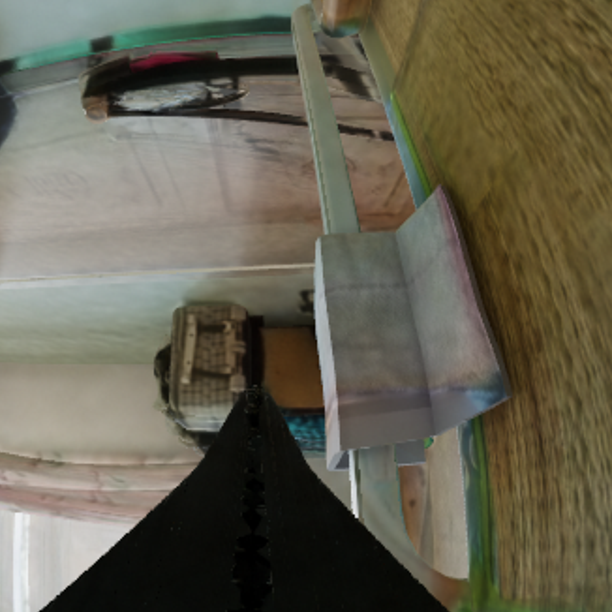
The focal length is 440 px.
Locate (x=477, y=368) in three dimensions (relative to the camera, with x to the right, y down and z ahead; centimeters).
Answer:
(9.5, 3.5, 22.9)

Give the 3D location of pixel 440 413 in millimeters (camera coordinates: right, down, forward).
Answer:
(82, 66, 254)

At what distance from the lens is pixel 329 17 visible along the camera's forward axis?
0.40 metres

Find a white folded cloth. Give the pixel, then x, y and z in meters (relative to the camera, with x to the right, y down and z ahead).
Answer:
[387, 323], at (0.055, 0.012, 0.293)

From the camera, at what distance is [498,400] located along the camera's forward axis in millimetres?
211

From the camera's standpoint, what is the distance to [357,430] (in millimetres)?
259

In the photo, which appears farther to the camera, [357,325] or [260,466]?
[357,325]

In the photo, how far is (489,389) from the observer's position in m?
0.22

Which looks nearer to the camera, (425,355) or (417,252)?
(425,355)

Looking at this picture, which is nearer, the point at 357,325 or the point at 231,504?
the point at 231,504

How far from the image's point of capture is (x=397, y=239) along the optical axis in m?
0.33

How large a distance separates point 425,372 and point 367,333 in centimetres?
4.7

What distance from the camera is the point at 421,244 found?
295mm

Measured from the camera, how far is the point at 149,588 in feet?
0.12

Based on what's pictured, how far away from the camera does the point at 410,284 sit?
303 millimetres

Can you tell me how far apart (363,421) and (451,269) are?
0.11 metres

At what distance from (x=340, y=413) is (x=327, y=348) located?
0.05 metres

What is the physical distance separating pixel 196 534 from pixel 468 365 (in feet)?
0.72
